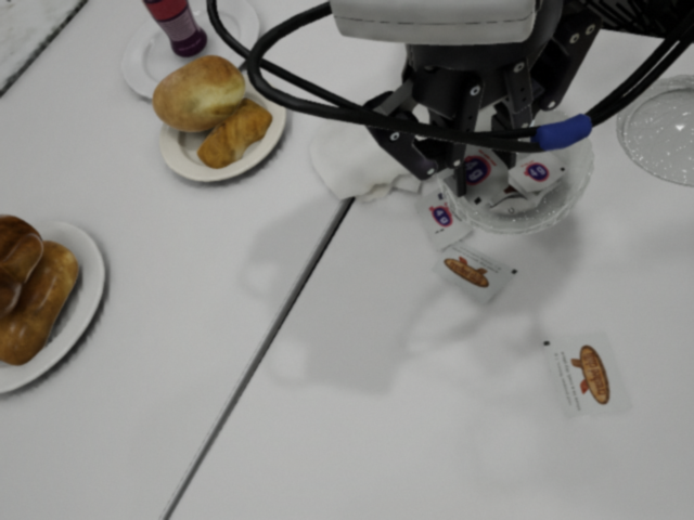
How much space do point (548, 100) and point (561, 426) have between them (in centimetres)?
23.1

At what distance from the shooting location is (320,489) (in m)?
0.391

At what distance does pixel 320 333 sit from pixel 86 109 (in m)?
0.454

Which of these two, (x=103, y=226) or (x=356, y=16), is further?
(x=103, y=226)

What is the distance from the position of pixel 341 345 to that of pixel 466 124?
22.8 centimetres

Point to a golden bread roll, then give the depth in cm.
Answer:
(215, 87), 52.8 cm

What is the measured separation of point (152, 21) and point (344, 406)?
588mm

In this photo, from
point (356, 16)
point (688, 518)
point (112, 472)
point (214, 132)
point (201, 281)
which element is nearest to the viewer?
point (356, 16)

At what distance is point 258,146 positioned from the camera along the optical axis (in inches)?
21.78

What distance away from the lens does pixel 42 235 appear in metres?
0.559

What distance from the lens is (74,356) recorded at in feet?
1.613

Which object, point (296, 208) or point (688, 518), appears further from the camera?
point (296, 208)

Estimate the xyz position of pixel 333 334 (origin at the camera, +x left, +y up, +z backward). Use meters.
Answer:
(0.012, -0.064, -0.447)

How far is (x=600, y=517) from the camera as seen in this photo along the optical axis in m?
0.346

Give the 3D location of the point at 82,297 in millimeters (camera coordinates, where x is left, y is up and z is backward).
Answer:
(264, -37, -514)

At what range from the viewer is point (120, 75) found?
2.220 feet

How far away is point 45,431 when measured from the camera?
46.2 cm

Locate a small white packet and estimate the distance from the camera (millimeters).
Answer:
[479, 270], 441 millimeters

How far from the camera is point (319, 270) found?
1.571ft
